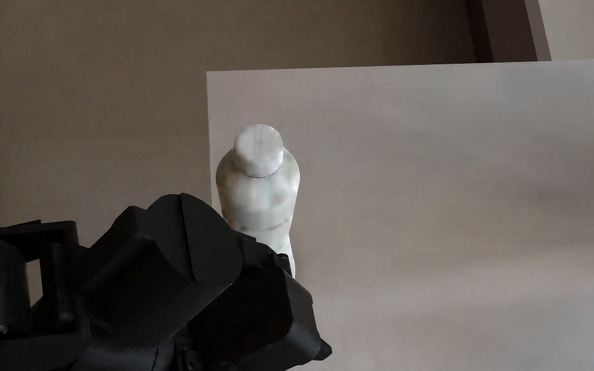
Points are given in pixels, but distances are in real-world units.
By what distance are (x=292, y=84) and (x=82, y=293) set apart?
2.499 ft

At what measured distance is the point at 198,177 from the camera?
2508 mm

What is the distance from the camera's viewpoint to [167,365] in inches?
37.09

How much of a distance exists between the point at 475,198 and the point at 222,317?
0.632 m

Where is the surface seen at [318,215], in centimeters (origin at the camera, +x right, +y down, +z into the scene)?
(1.8, 2.6, 153.8)

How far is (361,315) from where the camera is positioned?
4.830ft

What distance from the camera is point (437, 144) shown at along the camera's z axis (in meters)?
1.591

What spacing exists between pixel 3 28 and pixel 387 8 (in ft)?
1.929

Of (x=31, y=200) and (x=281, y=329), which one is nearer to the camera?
(x=281, y=329)

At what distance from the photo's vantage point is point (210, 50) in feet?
8.737

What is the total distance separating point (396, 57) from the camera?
2662 mm

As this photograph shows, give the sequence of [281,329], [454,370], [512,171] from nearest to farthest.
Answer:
[281,329], [454,370], [512,171]

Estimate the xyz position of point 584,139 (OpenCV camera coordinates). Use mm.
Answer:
(260, -42, 1598)

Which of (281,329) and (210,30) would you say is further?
(210,30)

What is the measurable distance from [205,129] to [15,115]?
279 mm

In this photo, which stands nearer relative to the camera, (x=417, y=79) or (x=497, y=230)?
(x=497, y=230)

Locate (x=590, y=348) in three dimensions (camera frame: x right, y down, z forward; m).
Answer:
(0.242, 0.135, 1.456)

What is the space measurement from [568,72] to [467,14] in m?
1.078

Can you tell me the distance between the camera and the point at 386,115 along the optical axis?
161.2 centimetres

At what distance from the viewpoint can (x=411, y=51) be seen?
2671 mm

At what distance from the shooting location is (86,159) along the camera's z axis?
252.6cm

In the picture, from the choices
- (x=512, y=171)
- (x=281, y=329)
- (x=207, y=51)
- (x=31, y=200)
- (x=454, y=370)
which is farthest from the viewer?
(x=207, y=51)

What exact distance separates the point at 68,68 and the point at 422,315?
1276 mm
